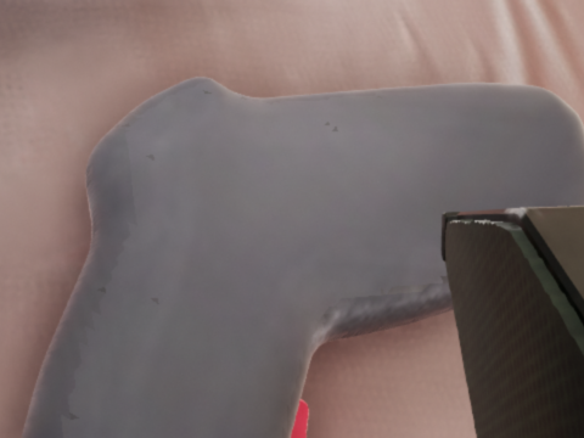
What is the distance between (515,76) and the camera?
24.5 cm

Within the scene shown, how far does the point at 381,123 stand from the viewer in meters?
0.171

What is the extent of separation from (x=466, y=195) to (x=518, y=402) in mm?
120

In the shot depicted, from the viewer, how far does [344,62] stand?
22.3cm

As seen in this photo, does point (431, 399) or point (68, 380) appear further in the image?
point (431, 399)

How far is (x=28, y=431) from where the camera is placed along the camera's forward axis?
140 millimetres

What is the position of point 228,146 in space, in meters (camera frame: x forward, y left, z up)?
(0.155, 0.013, 0.014)

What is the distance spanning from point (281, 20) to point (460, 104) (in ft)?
0.210

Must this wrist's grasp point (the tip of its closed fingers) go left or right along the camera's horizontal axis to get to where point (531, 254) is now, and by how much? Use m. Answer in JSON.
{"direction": "right", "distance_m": 0.024}

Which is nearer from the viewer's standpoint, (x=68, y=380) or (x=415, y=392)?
(x=68, y=380)

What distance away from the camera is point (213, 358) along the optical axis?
0.463 feet

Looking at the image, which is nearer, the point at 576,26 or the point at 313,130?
the point at 313,130

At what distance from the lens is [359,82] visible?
22.3cm

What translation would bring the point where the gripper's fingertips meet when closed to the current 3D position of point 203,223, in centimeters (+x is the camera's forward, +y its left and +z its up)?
(5.7, 0.9, 0.2)

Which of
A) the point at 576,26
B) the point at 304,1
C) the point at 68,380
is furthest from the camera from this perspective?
the point at 576,26

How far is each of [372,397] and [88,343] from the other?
0.081 m

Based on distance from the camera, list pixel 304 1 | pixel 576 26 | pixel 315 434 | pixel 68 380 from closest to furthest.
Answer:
pixel 68 380 < pixel 315 434 < pixel 304 1 < pixel 576 26

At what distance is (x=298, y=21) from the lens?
0.728 feet

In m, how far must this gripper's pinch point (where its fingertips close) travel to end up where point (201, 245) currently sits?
0.056

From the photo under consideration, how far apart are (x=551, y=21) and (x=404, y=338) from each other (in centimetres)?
12.6

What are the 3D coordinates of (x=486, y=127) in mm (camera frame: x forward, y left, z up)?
(180, -45, 21)

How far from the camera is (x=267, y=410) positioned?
0.144 meters

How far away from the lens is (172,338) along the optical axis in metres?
0.139

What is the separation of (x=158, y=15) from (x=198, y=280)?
9.1 cm

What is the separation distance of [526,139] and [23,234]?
4.63 inches

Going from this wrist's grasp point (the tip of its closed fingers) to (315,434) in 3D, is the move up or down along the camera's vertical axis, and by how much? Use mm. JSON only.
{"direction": "down", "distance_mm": 48}

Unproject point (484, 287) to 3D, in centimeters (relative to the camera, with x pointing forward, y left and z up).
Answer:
(6.7, -1.7, -0.6)
